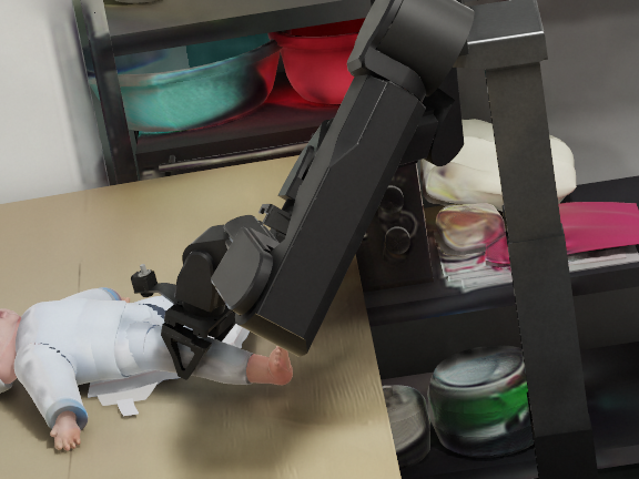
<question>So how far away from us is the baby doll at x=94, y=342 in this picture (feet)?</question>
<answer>Roughly 11.3 feet</answer>
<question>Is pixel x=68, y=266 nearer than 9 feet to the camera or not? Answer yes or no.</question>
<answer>No</answer>
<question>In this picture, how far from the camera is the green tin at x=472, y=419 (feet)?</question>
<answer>Roughly 14.6 feet</answer>
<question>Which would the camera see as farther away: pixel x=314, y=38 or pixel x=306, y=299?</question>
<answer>Pixel x=314, y=38</answer>
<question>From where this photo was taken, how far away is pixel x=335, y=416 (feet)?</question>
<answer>Roughly 10.9 feet</answer>
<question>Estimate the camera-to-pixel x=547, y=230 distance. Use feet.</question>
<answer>Roughly 11.1 feet</answer>
